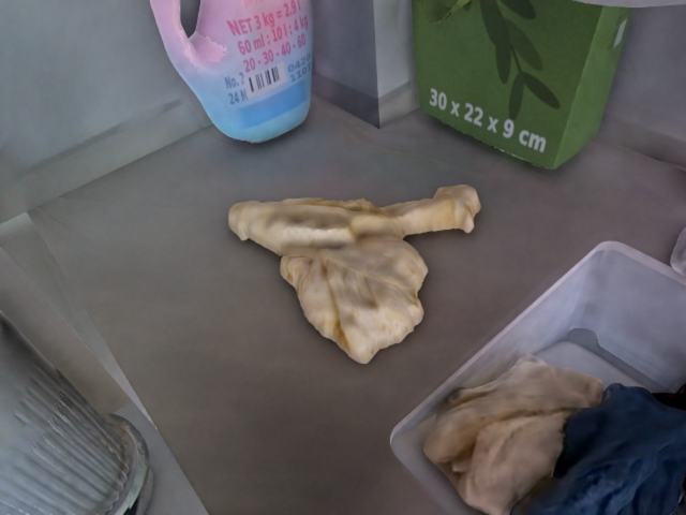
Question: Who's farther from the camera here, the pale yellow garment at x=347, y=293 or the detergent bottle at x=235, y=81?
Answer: detergent bottle

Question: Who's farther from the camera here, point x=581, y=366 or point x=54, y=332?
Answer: point x=54, y=332

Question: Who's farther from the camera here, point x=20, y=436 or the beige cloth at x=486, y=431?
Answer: point x=20, y=436

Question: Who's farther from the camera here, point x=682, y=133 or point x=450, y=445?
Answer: point x=682, y=133

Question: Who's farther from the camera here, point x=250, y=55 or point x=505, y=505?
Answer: point x=250, y=55

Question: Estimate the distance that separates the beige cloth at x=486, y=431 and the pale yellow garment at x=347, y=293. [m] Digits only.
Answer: 0.160

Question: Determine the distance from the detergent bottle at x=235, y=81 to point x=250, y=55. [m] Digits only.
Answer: 0.035

